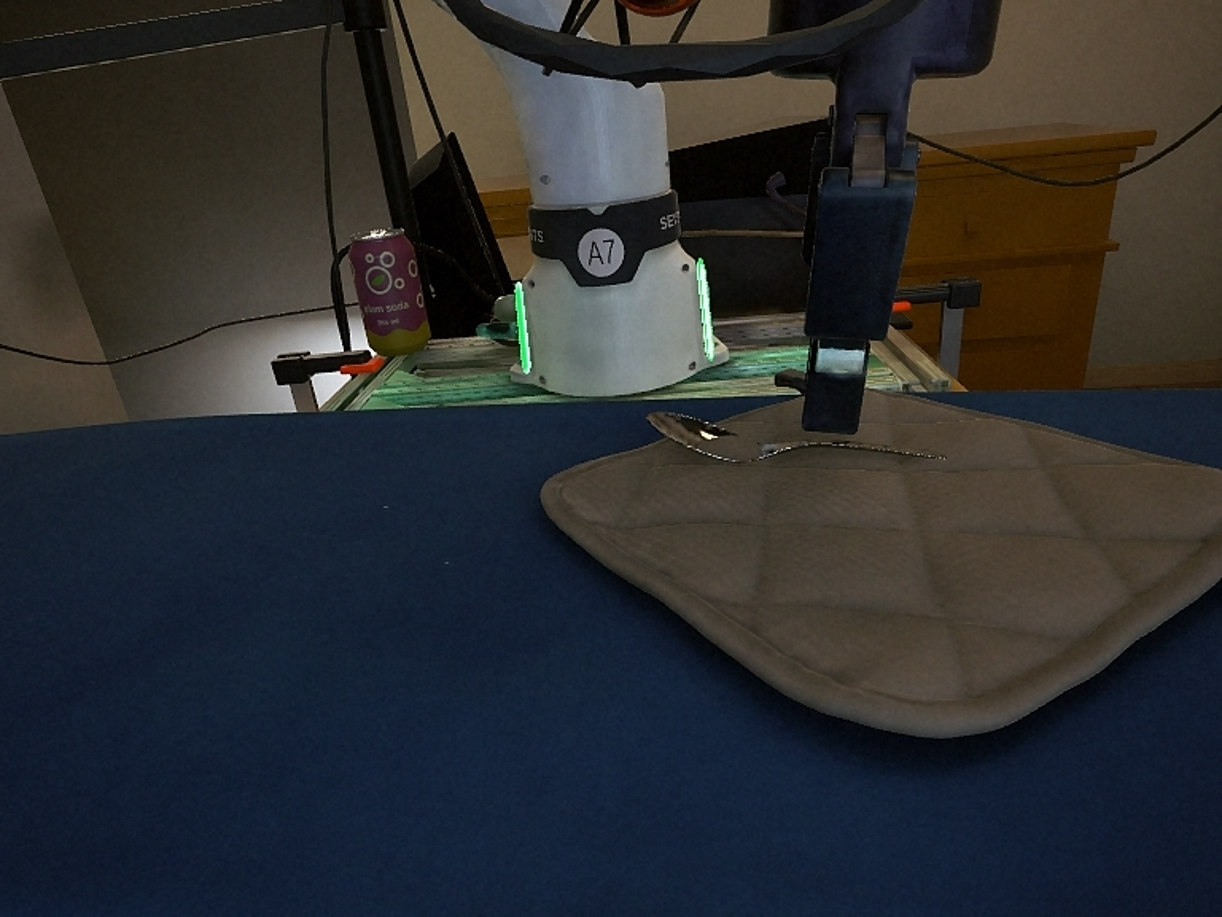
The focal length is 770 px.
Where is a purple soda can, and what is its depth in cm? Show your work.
Pixel: (387, 282)
Edges: (376, 231), (401, 354)
Span in the image = sqrt((401 - 376)^2 + (354 - 231)^2) = 126 px
Actual span: about 12.2 cm
Distance = focal length * actual span / span in the image = 770 * 12.2 / 126 = 74.6 cm
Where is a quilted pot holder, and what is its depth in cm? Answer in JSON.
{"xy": [925, 583], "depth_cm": 23.8}
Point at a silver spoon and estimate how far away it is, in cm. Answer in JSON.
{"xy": [700, 430], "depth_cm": 35.7}
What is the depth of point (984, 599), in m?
0.23
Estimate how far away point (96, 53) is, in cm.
66.5
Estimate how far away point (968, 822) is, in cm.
16.9
